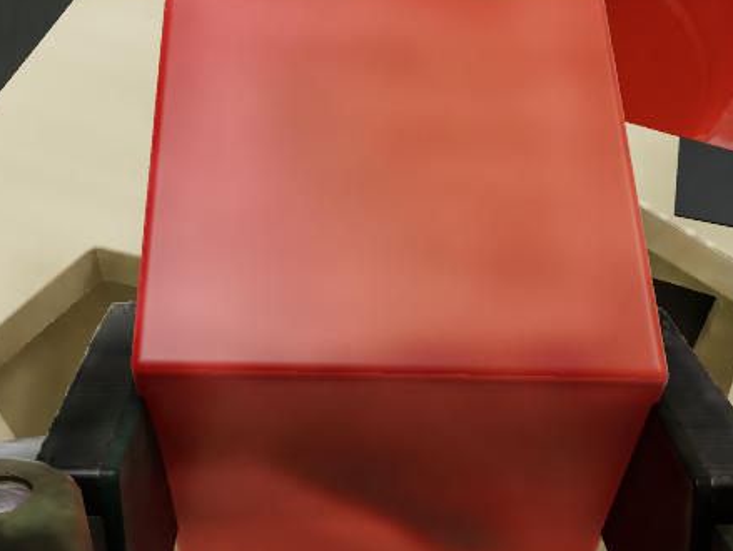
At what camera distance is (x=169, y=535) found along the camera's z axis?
0.113 metres

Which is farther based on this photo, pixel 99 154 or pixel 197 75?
pixel 99 154

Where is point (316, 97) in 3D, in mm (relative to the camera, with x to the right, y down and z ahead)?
(-5, -17, 114)

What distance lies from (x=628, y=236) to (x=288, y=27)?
0.131ft

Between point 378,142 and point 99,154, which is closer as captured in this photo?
point 378,142

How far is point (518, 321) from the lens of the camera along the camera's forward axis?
4.00 inches

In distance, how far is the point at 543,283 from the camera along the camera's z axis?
10.4cm

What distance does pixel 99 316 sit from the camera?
197mm

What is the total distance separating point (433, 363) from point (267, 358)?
0.014 m

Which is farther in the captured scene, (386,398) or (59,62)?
(59,62)

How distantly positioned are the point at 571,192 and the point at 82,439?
0.049 metres

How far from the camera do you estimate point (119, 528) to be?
0.295 ft

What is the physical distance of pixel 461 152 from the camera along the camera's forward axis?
11.2cm

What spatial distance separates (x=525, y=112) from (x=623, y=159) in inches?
0.41

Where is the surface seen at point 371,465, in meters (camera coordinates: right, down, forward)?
(0.000, 0.018, 0.110)

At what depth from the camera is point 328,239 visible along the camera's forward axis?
4.15 inches

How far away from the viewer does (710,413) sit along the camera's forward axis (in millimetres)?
100
